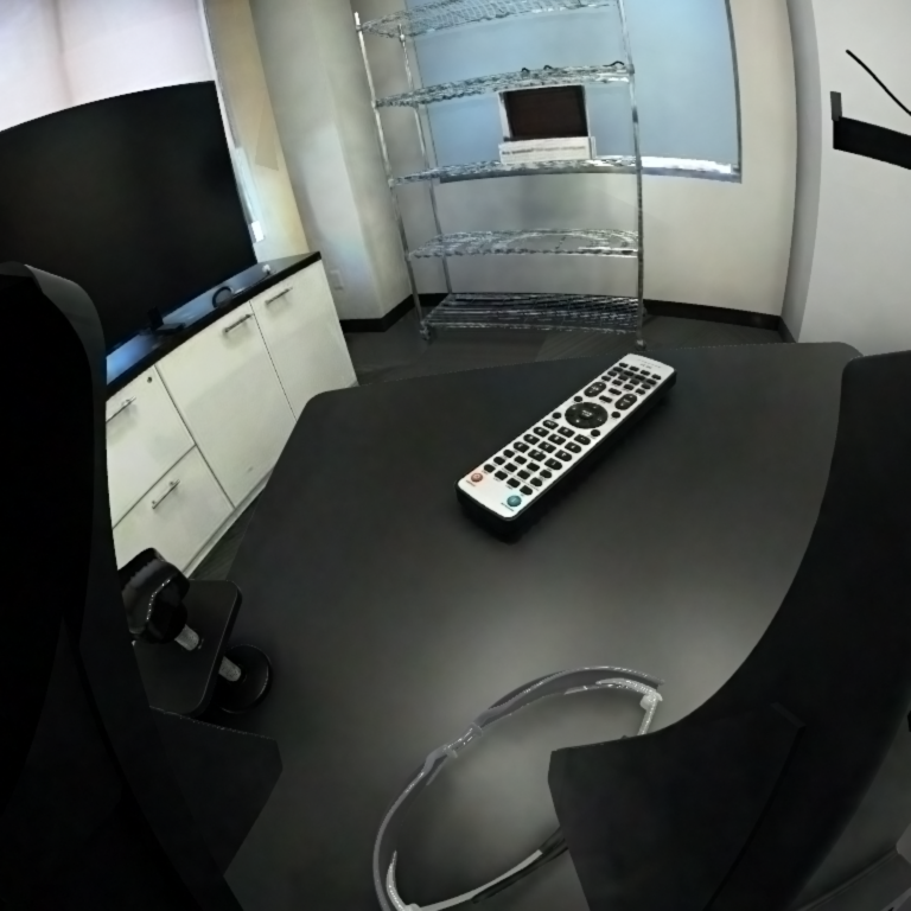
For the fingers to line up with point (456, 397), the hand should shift 12 mm to the right.
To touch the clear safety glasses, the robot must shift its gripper 15 mm to the left, 88 mm down and 12 mm forward.
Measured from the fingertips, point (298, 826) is 113 mm away.
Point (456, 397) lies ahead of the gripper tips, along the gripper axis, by 290 mm.
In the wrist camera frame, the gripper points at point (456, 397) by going up.
